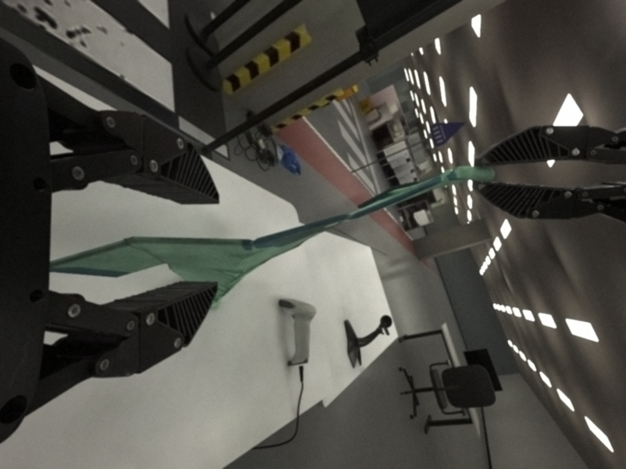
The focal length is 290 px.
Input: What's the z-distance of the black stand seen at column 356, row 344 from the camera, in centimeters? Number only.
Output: 114.1
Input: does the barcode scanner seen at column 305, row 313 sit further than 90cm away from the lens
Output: No
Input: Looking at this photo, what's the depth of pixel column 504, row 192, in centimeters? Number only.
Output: 24.7
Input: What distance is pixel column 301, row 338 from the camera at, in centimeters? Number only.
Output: 68.8
